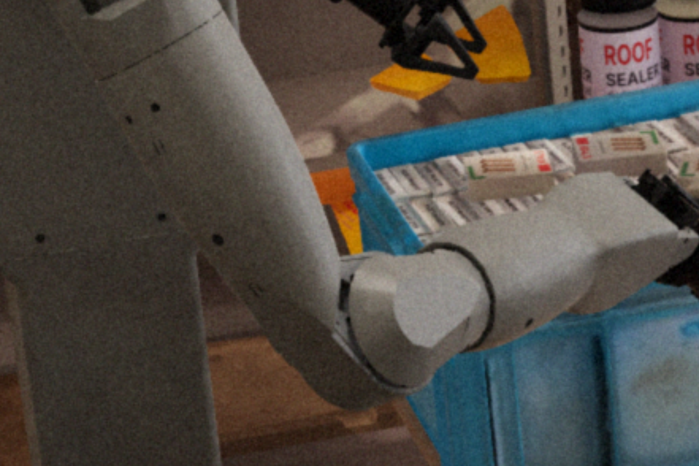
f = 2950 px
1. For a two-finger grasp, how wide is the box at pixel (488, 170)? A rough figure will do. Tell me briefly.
I'd estimate 0.1m.
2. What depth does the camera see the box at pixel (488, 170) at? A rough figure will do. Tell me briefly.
Depth: 3.1m.
